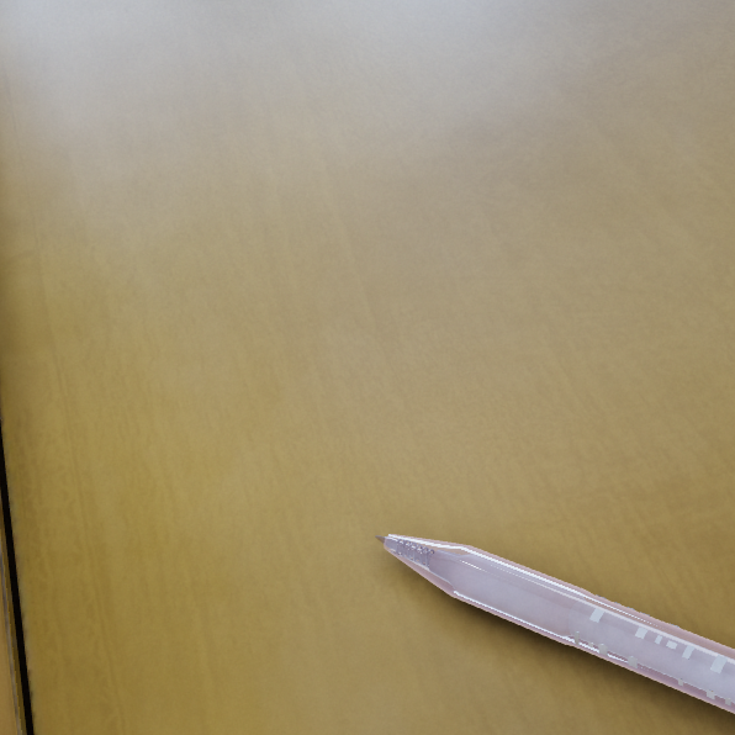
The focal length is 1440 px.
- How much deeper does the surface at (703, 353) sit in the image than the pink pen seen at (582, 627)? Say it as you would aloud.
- sixty-eight millimetres
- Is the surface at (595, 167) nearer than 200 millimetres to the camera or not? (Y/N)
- N
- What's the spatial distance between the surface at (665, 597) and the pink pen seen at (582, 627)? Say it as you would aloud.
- twenty-four millimetres
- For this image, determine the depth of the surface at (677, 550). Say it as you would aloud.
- two hundred ninety-four millimetres
